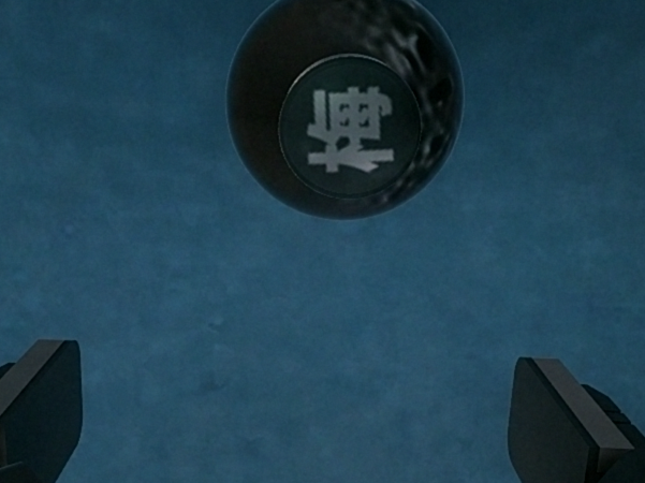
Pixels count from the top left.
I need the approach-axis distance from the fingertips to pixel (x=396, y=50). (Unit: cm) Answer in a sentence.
Depth-wise, along the approach, pixel (x=396, y=50) lies in front of the fingers by 4.1 cm.
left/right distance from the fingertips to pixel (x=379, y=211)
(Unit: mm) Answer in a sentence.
Relative to the jaws, the side-to-side position of pixel (x=379, y=211) is 22 mm right.
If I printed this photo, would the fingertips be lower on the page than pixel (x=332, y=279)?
Yes.
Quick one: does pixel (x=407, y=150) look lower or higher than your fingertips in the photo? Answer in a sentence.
In the photo, pixel (x=407, y=150) appears higher than the fingertips.
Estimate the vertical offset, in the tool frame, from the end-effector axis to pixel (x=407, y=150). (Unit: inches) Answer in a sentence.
The up/down move of the end effector in its own frame that lines it up with pixel (x=407, y=150) is 1.8 in up.
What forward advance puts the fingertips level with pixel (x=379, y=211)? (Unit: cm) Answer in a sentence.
Along the tool axis, pixel (x=379, y=211) sits beyond the tool tip by 5.5 cm.
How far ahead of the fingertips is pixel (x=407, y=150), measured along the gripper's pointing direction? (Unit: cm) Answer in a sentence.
Pixel (x=407, y=150) lies ahead of the gripper tips, along the gripper axis, by 1.4 cm.
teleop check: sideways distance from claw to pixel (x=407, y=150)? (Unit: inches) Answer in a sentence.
The horizontal offset in the image from the tool tip to pixel (x=407, y=150) is 0.9 in right.
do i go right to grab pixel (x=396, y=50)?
yes
